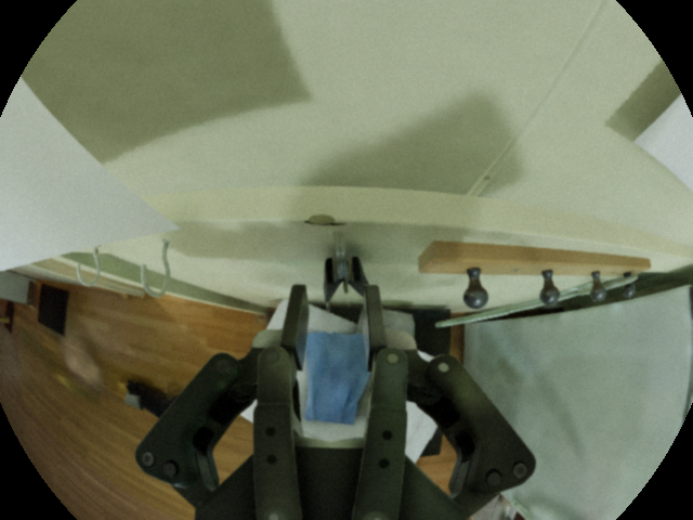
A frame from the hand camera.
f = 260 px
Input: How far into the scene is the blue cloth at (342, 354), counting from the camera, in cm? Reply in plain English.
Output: From where the picture was taken, the blue cloth at (342, 354) is about 66.8 cm away.
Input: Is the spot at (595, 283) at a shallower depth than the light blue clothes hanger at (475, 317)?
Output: yes
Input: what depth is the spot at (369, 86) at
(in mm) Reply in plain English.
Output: Relative to the camera, the spot at (369, 86) sits at a depth of 77 mm.
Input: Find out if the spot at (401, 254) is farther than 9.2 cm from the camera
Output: yes
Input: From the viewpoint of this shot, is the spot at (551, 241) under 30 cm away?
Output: yes
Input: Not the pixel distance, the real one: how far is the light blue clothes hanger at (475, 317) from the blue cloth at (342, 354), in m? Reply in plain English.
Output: The actual distance between the light blue clothes hanger at (475, 317) and the blue cloth at (342, 354) is close to 0.429 m.
